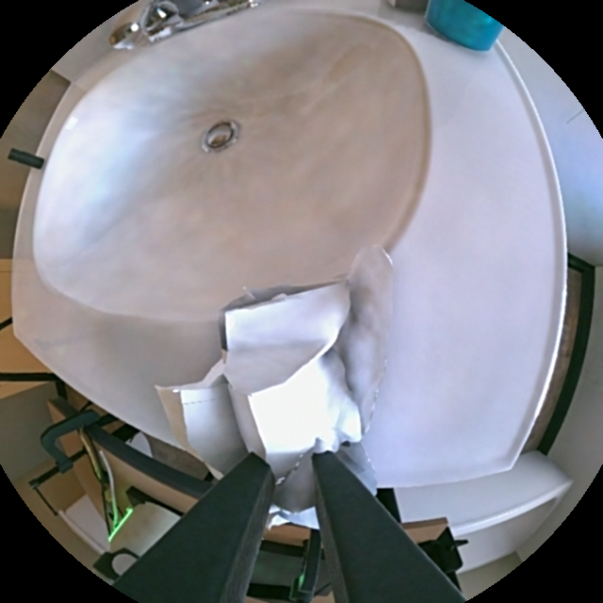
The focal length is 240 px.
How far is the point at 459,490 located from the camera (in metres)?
0.70

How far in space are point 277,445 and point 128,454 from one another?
331mm

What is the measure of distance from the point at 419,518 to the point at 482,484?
45.2 cm

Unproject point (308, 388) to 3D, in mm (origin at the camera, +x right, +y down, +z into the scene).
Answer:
(2, 27, 69)

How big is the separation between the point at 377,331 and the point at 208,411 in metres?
0.06

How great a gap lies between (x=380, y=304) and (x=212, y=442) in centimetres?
6.8

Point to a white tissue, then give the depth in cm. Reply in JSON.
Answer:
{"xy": [267, 375], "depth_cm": 6.5}

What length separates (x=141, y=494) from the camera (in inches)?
7.93

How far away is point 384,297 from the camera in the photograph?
6.9 centimetres

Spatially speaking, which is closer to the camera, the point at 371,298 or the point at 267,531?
the point at 371,298

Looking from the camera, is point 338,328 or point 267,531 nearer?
point 338,328

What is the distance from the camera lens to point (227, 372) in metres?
0.07

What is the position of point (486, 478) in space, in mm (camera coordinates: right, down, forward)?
(991, 945, 724)

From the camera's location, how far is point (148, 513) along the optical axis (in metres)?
0.17

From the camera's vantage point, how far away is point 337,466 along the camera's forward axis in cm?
5.3

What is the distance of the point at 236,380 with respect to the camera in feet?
0.21

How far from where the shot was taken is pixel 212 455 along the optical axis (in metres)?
0.06
